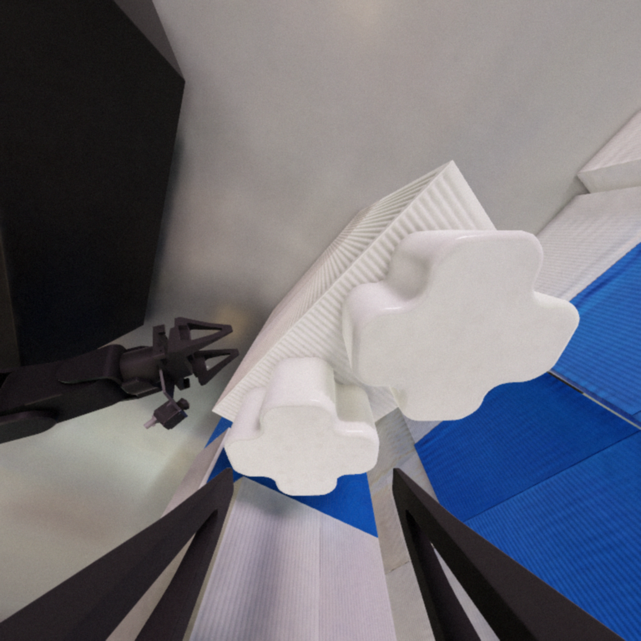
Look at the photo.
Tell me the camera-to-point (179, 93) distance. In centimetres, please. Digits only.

29

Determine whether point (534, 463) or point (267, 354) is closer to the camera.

point (267, 354)

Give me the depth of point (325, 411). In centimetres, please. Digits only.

14

